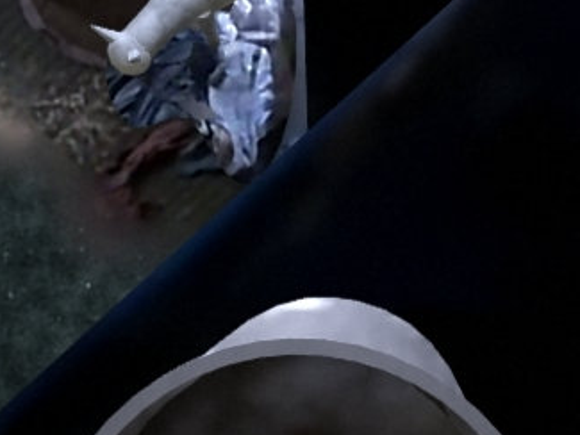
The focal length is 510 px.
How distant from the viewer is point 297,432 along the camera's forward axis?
0.128 meters

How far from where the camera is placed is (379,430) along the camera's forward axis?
0.417 ft

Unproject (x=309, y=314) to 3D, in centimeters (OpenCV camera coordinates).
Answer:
(0.5, 2.4, 12.1)

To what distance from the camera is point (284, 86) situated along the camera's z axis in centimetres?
105.7

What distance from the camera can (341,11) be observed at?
0.510m

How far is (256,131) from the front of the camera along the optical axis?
1.044 meters

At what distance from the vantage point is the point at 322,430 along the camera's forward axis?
13.0 cm

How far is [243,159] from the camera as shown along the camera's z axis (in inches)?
40.95

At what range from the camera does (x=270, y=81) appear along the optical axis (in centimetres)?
105.4

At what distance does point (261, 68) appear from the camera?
1055 millimetres
